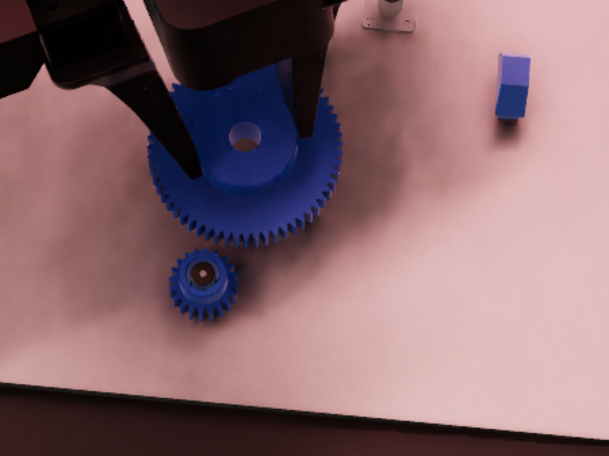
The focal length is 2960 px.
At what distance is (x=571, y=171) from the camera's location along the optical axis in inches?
38.47

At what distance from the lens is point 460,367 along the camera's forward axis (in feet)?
3.15

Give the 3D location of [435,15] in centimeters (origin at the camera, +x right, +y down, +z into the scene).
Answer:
(4.4, -7.1, 99.0)

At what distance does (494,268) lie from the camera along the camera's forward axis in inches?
38.12

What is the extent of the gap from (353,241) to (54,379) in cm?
10.8

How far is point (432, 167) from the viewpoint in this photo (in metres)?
0.98

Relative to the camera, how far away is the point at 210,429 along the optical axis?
0.96m

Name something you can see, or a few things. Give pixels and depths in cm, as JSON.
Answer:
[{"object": "blue block", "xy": [506, 81], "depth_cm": 95.7}]

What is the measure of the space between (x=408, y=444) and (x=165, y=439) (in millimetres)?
78

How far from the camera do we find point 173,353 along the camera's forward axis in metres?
0.96

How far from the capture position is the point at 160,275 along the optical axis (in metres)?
0.97

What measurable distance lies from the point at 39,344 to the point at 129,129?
3.07 inches

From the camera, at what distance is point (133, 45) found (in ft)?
2.86

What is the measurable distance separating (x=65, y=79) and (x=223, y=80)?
65 mm

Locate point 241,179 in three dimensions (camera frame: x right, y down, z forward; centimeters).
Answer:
(-2.0, -1.5, 93.0)
